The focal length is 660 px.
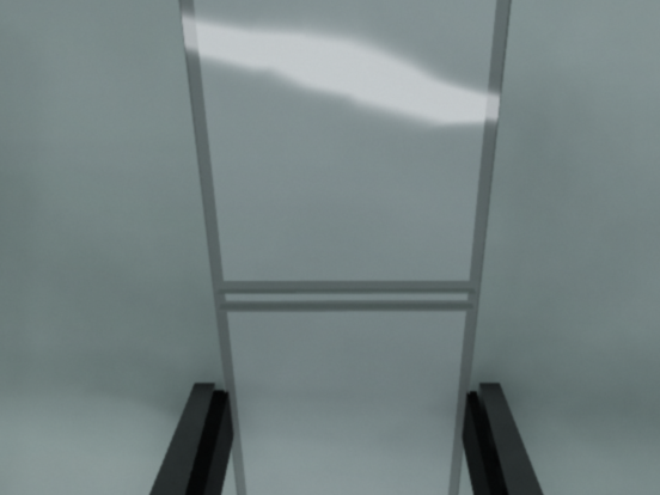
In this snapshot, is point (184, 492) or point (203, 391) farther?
point (203, 391)

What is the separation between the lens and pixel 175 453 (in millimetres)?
116

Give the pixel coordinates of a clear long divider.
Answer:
(342, 182)

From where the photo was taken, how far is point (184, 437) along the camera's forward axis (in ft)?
0.393

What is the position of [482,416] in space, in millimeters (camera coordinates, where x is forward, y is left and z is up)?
(123, -29, -32)

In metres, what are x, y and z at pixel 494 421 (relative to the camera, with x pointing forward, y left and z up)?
(0.121, -0.031, -0.032)

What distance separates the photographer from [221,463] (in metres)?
0.124

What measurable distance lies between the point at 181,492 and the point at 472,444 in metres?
0.053

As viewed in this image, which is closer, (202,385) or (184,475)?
(184,475)

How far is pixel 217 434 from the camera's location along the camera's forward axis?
121 mm

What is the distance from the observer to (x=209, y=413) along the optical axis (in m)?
0.126

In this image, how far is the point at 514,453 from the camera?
0.375 feet

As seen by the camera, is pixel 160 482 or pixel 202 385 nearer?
pixel 160 482

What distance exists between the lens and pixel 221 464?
0.124 m

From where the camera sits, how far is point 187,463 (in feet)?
0.374
